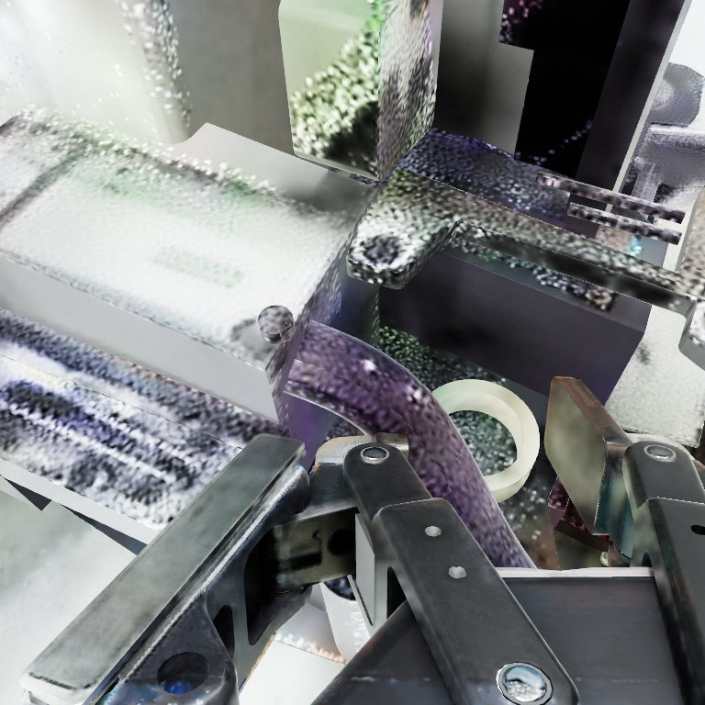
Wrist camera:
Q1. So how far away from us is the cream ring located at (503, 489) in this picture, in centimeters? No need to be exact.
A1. The camera is 16cm from the cream ring located at (503, 489).

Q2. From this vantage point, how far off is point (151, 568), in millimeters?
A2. Roughly 88mm.

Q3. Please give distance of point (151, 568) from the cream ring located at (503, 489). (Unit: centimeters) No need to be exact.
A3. Approximately 10cm.

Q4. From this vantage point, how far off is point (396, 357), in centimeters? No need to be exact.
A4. 20cm.

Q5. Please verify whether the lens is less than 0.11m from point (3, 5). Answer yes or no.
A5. no

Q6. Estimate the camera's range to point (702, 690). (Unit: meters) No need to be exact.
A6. Its depth is about 0.07m.

